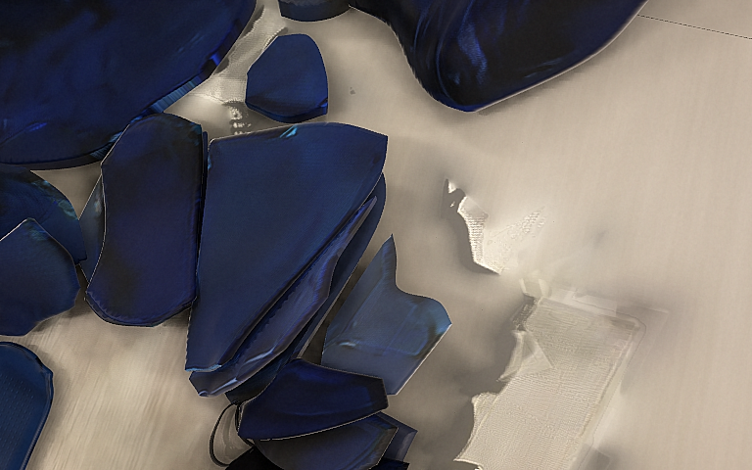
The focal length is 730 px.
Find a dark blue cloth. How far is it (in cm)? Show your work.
Position in the image: (280, 412)
Edges: (240, 410), (382, 378)
Apparent size = sqrt((382 - 240)^2 + (410 - 378)^2) = 146 px
Actual size: about 11.1 cm
Depth = focal length * actual size / apparent size = 730 * 11.1 / 146 = 55.5 cm
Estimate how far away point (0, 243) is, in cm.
55.8
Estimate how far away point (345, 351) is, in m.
0.565
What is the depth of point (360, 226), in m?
0.608
